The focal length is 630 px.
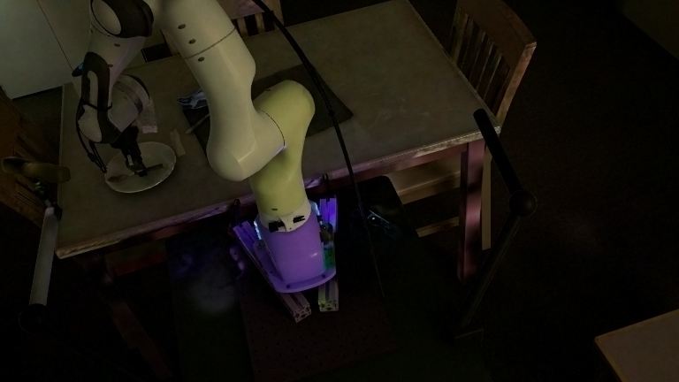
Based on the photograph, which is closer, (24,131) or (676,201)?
(24,131)

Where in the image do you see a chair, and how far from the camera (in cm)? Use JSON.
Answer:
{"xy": [498, 32], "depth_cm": 189.8}

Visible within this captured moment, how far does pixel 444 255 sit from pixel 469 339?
108.8 cm

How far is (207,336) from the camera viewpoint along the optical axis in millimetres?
1409

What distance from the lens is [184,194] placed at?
169.2cm

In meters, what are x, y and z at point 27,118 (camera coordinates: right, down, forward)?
(-0.972, -0.227, 1.978)

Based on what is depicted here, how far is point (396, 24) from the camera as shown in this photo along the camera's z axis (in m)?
2.145

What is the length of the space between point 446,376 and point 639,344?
61.7 cm

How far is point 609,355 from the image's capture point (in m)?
1.574

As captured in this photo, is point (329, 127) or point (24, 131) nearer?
point (329, 127)

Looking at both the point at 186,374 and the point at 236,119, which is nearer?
the point at 236,119

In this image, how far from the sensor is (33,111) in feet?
10.990

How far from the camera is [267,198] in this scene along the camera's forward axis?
1308 mm

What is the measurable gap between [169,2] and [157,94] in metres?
0.979

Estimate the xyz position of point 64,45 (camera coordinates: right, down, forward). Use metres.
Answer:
(-1.437, -0.759, 3.308)

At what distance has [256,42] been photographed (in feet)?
7.103

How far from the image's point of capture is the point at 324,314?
1398 millimetres

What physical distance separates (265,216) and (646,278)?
1532 millimetres
